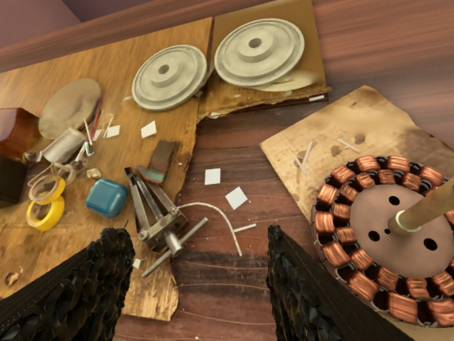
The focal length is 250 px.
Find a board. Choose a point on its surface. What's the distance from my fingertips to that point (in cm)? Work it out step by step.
Where the fingertips would meet: at (198, 243), depth ≈ 8.0 cm
Board: at (223, 98), depth ≈ 35.8 cm
Ahead = object depth - fingertip depth = 35.8 - 8.0 = 27.8 cm
Right of the fingertips ≈ 1.1 cm
Down from the fingertips ≈ -10.0 cm
Total distance = sqrt(ahead^2 + right^2 + down^2) = sqrt(27.8^2 + 1.1^2 + (-10.0)^2) = 29.6 cm
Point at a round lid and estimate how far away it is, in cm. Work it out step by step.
Pixel: (57, 119)
Opposite edges: (43, 137), (97, 83)
Size in the image = sqrt((97 - 43)^2 + (137 - 83)^2) = 76 px
True size ≈ 13.4 cm
Distance from the camera = focal length * true size / size in the image = 250 * 13.4 / 76 = 44.1 cm
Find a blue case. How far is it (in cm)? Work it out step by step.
Pixel: (102, 200)
Opposite edges: (99, 214), (114, 181)
Size in the image = sqrt((114 - 99)^2 + (214 - 181)^2) = 36 px
True size ≈ 4.4 cm
Distance from the camera = focal length * true size / size in the image = 250 * 4.4 / 36 = 30.6 cm
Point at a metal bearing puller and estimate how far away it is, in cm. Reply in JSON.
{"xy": [163, 229], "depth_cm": 27.3}
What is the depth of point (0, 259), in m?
0.350
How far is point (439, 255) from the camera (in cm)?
18.7
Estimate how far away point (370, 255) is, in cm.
19.4
